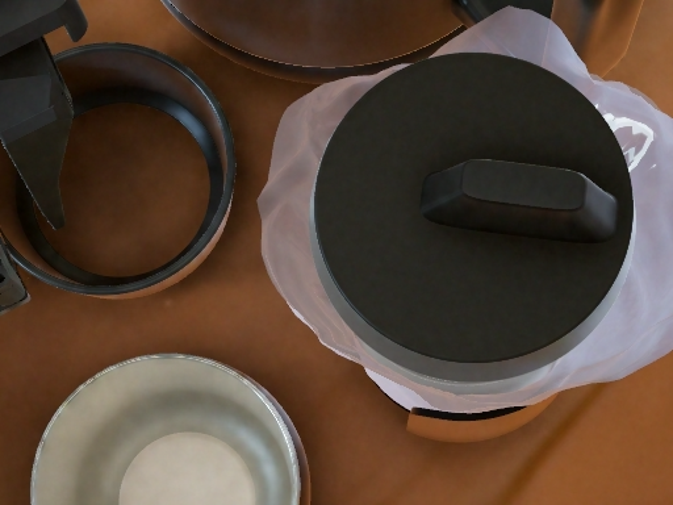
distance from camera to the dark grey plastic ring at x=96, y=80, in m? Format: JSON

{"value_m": 0.587}

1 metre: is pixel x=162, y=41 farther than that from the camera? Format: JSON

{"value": false}

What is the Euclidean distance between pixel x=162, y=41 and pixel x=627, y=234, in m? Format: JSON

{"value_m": 0.224}

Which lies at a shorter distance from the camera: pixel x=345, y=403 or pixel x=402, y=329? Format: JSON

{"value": "pixel x=402, y=329"}

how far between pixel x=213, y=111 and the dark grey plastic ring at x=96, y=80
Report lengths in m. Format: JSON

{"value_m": 0.045}

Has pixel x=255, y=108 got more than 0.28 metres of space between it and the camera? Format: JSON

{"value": true}

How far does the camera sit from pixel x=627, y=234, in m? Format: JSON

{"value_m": 0.420}

